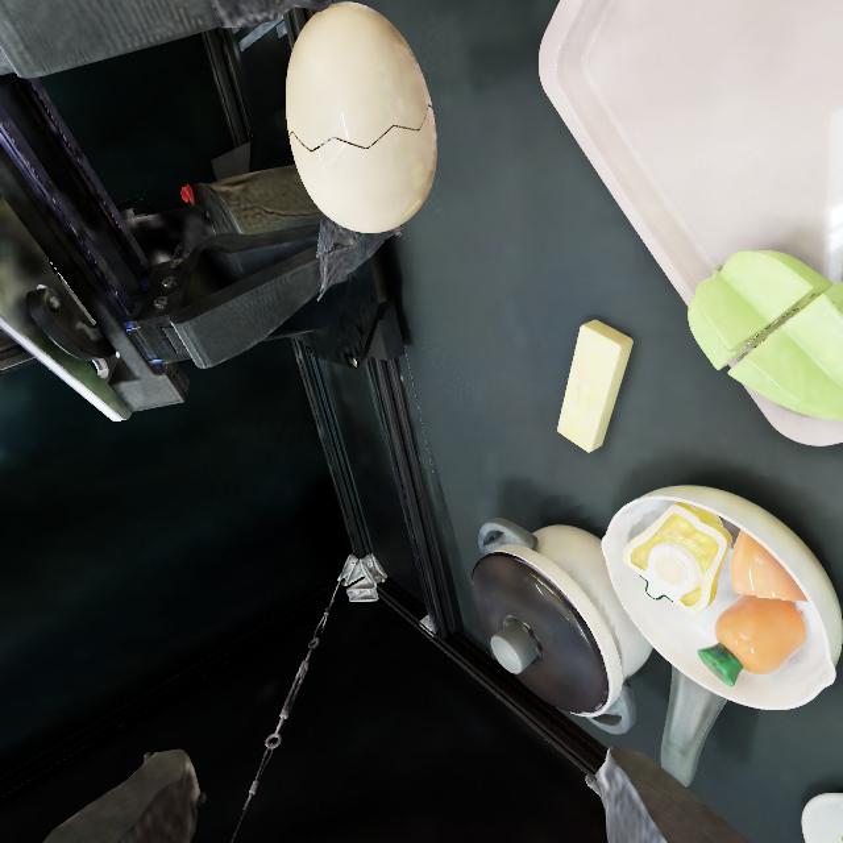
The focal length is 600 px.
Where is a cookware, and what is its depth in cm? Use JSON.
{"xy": [510, 607], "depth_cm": 38.5}
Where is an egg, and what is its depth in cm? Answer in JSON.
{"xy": [337, 48], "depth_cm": 14.9}
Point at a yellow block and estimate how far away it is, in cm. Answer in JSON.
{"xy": [589, 385], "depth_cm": 33.5}
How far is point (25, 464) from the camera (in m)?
0.578
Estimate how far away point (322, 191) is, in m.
0.171
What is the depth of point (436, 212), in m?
0.405
